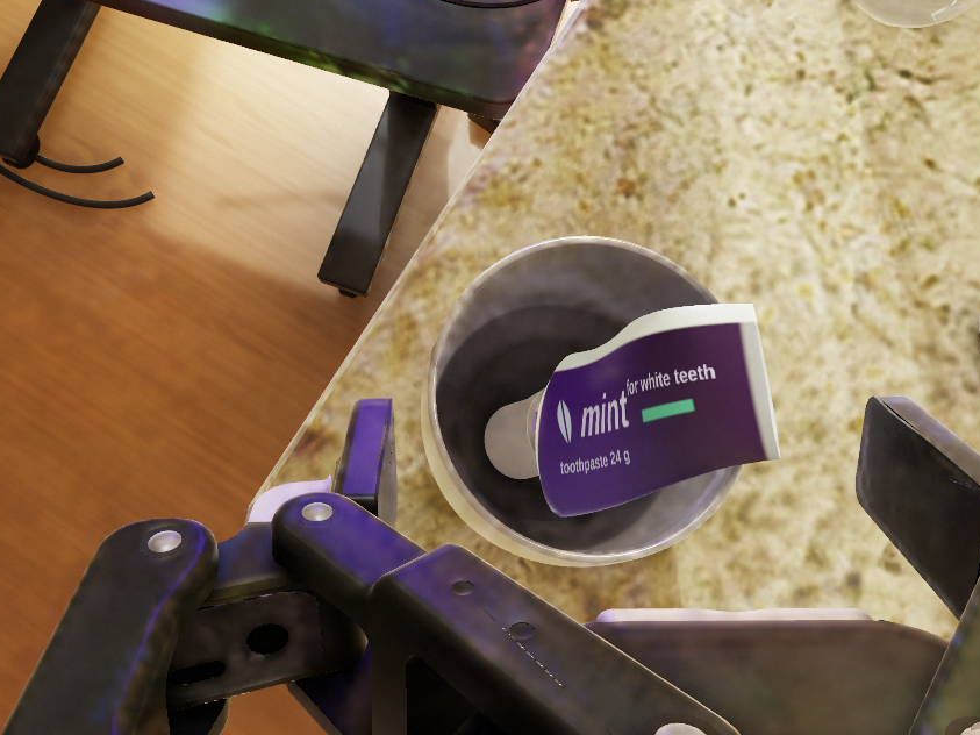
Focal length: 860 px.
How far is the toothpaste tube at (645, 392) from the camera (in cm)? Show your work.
Real size ≈ 4.5 cm
Edges: (626, 325), (672, 484)
Size in the image = √((672 − 626)² + (484 − 325)²) = 166 px
Depth = focal length × real size / size in the image = 860 × 4.5 / 166 = 23.3 cm
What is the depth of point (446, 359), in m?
0.284
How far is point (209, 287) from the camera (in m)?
1.212
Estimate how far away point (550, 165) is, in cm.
33.6
